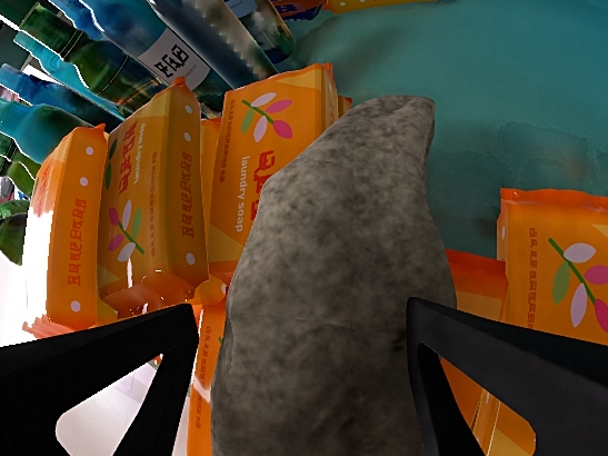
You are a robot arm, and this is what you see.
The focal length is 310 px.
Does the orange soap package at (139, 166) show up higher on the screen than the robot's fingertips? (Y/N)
Y
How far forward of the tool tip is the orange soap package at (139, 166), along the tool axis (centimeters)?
6.4 cm
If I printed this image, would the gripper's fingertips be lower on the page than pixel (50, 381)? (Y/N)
N
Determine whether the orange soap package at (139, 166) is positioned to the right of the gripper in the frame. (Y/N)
N
